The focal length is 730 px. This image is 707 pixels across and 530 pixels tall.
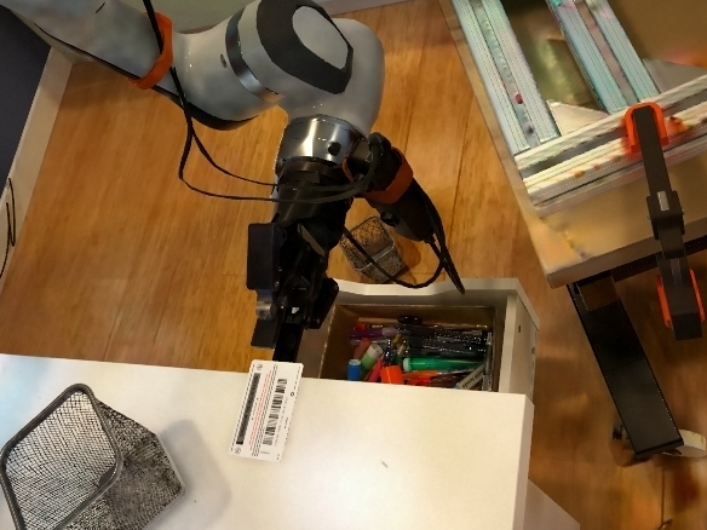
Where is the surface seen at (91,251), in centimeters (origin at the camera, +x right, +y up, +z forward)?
(-69.0, 3.7, 193.2)

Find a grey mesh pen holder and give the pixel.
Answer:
(159, 466)

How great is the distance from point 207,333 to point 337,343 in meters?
0.717

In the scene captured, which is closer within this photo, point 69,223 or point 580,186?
point 580,186

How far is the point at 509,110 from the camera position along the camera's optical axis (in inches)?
22.29

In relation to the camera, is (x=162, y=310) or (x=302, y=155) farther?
(x=162, y=310)

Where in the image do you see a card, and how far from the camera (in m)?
[258,431], 0.630 m

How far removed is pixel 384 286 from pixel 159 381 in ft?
1.199

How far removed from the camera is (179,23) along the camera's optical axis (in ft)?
6.791

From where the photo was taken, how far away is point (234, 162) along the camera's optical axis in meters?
1.853

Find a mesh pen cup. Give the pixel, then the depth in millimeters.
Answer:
[395,264], 1523 millimeters

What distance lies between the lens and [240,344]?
160.2 centimetres

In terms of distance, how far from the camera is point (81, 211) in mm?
2019

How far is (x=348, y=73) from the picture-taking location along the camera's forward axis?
0.701 meters

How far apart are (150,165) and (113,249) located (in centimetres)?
25.6

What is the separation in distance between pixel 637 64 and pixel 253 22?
32.9 cm

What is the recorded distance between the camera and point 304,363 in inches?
40.88

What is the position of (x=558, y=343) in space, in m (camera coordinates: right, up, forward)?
(0.367, -0.140, 1.313)

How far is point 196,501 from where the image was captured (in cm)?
62.7

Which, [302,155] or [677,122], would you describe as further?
[302,155]
